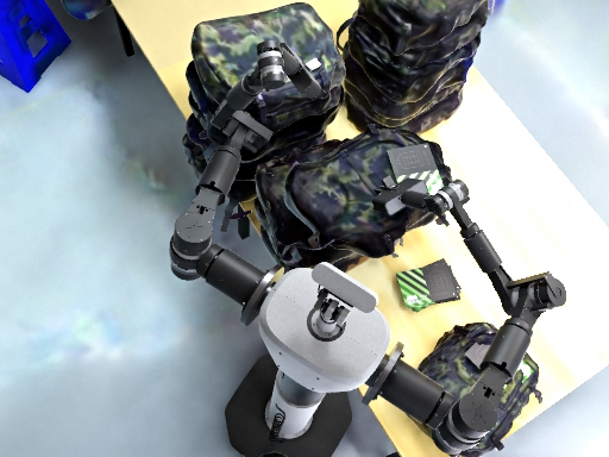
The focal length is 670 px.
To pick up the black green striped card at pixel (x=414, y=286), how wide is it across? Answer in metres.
0.13 meters.
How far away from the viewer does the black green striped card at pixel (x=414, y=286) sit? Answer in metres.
2.47 meters.
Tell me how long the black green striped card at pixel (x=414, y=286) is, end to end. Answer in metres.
0.20 meters.
